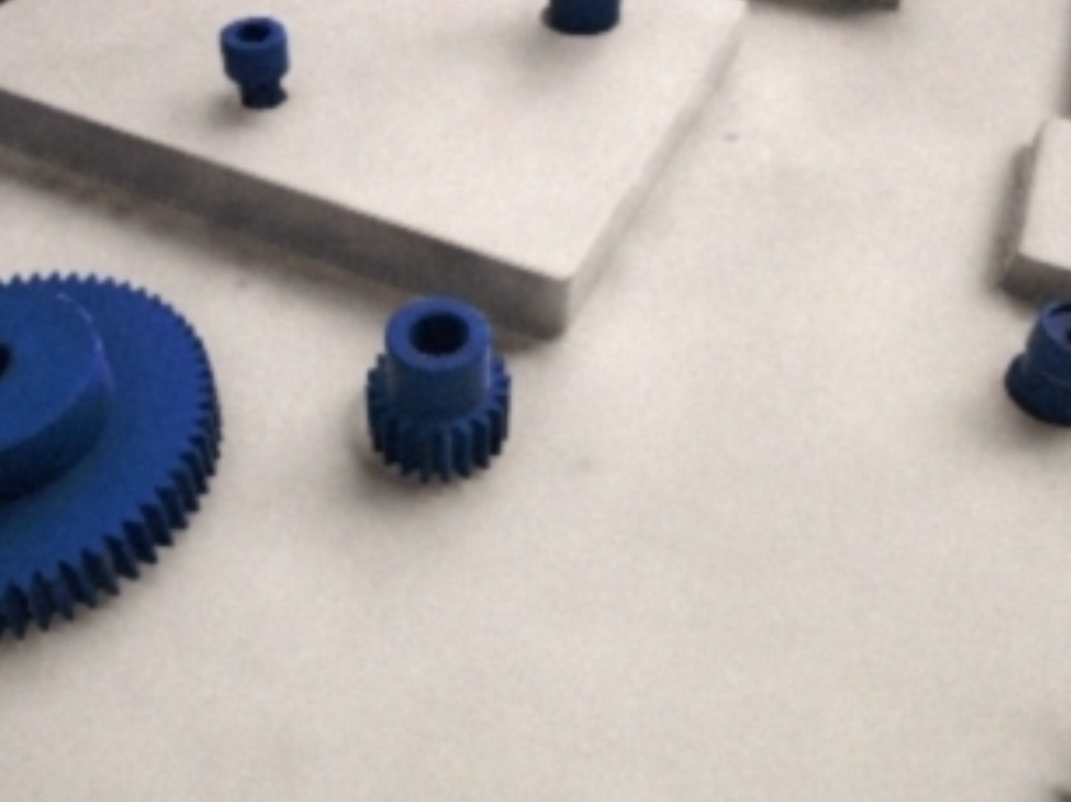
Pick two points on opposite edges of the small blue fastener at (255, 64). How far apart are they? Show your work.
Physical span ≈ 1.7 cm
Opposite edges: (255, 18), (255, 108)
Apparent span = 108 - 18 = 90 px
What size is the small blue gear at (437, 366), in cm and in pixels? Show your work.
Physical span ≈ 2.6 cm
Opposite edges: (437, 298), (437, 475)
Apparent span = 475 - 298 = 177 px
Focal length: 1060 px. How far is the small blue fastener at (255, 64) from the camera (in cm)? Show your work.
Distance = focal length × physical span / apparent span = 1060 × 1.7 / 90 = 20.0 cm
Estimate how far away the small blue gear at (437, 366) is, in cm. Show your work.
Distance = focal length × physical span / apparent span = 1060 × 2.6 / 177 = 15.6 cm
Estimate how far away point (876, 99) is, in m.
0.235
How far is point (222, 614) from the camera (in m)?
0.142
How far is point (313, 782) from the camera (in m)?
0.126
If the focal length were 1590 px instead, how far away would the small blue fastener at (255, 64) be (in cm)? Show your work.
Distance = focal length × physical span / apparent span = 1590 × 1.7 / 90 = 30.0 cm
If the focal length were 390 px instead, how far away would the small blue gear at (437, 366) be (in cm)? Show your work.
Distance = focal length × physical span / apparent span = 390 × 2.6 / 177 = 5.7 cm
